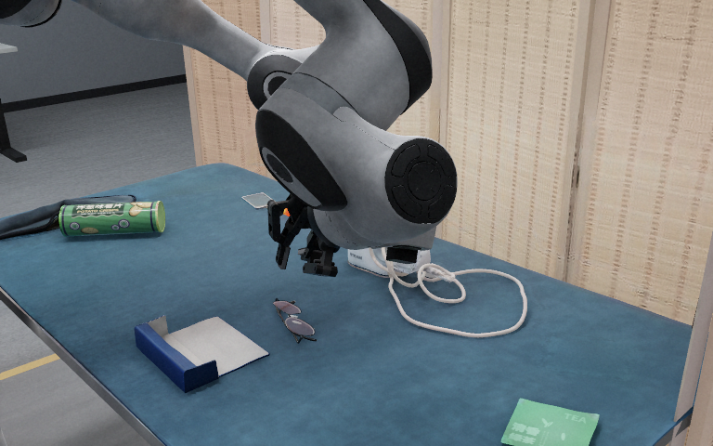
**What's the depth of the green can at column 90, row 215 in this frame? Answer in m.**
1.47

**Need depth of the open box at column 215, row 352 from the camera. Answer in m.**
1.06

**which is nearer, the point at column 493, row 196 or the white garment steamer at column 390, row 266**
white garment steamer at column 390, row 266

**In three-dimensional space, how far apart are the point at column 404, row 227 and the open box at column 215, row 352? Answer in m.**
0.56

**Say how far the white garment steamer at column 390, row 266 is from the green can at column 90, row 215. Answer in m.**
0.67

**depth from camera for the glasses at column 298, row 328
Answer in m.**
1.09

**Give me the range from the camera to the point at column 404, row 227. Answer in m.**
0.59

**Depth reading at the point at column 234, row 112? Answer in m.**
2.31

